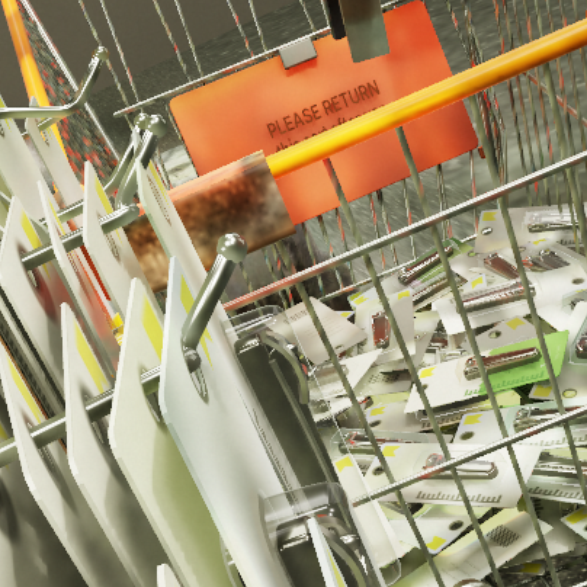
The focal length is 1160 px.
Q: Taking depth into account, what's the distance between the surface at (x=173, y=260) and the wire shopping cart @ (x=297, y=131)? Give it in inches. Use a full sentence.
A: The distance separating the surface at (x=173, y=260) and the wire shopping cart @ (x=297, y=131) is roughly 37.9 inches.
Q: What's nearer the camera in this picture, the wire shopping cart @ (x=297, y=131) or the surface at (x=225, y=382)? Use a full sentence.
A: Between the wire shopping cart @ (x=297, y=131) and the surface at (x=225, y=382), the one that comes first in depth is the surface at (x=225, y=382).
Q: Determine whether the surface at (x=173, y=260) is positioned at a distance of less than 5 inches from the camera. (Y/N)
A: N
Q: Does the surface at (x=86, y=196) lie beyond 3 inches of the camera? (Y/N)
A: Y
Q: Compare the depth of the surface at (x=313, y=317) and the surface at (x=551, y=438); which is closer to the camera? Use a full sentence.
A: Of the surface at (x=313, y=317) and the surface at (x=551, y=438), the lower depth value goes to the surface at (x=313, y=317).
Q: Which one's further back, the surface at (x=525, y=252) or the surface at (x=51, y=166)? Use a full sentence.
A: Checking the surface at (x=525, y=252) against the surface at (x=51, y=166), the farther from the camera turns out to be the surface at (x=525, y=252).
